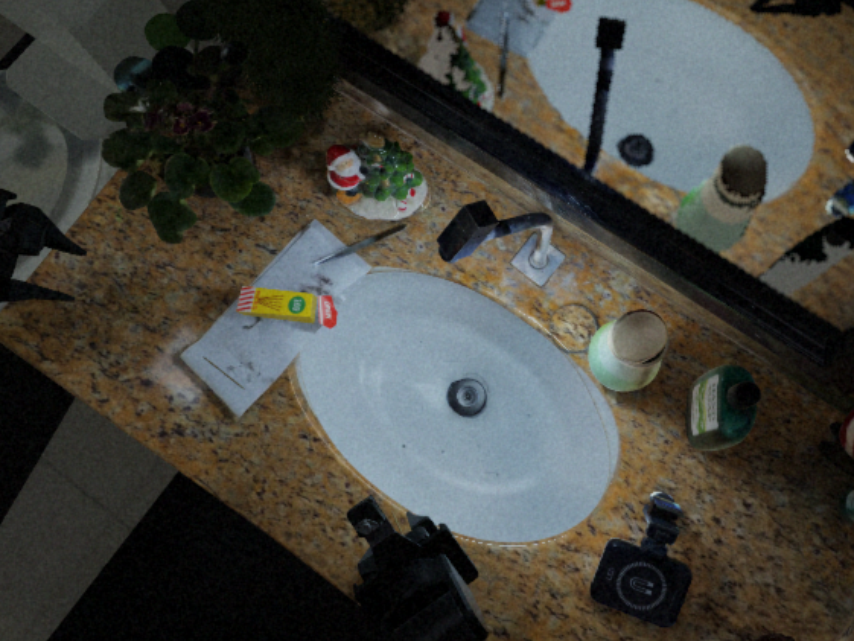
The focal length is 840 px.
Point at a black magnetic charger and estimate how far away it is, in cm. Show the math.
Pixel: (650, 574)
Opposite edges: (628, 615), (673, 499)
Size in the image = sqrt((673 - 628)**2 + (615 - 499)**2) = 124 px
Physical size ~ 12.5 cm
Distance from the camera = focal length * physical size / size in the image = 840 * 12.5 / 124 = 84.7 cm
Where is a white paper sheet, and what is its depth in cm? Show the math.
Pixel: (277, 341)
Opposite edges: (226, 309), (286, 368)
Size in the image = sqrt((286 - 226)**2 + (368 - 309)**2) = 84 px
Physical size ~ 9.9 cm
Distance from the camera = focal length * physical size / size in the image = 840 * 9.9 / 84 = 99.0 cm
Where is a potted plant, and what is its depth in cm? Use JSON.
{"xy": [210, 149], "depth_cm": 93.9}
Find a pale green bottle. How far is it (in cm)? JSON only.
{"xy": [612, 379], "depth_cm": 87.0}
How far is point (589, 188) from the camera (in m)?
0.830
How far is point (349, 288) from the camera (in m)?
0.964
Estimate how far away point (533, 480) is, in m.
1.036
